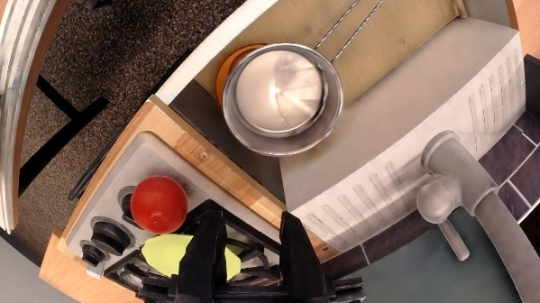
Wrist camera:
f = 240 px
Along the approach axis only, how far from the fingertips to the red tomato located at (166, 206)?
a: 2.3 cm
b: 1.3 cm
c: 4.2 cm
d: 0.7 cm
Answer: a: 2.3 cm
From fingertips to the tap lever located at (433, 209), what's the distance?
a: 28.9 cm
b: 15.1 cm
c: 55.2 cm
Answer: b: 15.1 cm
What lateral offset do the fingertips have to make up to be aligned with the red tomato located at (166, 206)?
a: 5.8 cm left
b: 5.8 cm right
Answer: a: 5.8 cm left
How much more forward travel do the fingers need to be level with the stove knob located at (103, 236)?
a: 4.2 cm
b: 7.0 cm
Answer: a: 4.2 cm
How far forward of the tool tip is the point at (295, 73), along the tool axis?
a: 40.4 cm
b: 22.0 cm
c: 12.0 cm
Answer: c: 12.0 cm
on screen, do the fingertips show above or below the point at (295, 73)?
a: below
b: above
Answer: a: below
